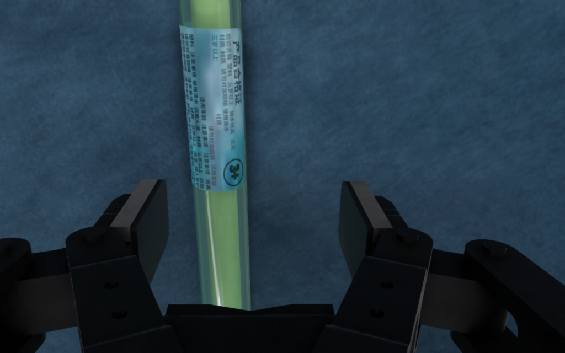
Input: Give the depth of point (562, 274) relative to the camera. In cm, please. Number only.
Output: 30.4
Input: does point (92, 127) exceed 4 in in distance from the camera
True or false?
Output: true
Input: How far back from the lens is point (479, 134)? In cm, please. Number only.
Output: 26.7
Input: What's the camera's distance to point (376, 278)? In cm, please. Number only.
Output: 8.9
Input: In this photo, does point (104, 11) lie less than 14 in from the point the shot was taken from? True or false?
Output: true
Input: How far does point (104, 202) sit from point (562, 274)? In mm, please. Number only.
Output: 282
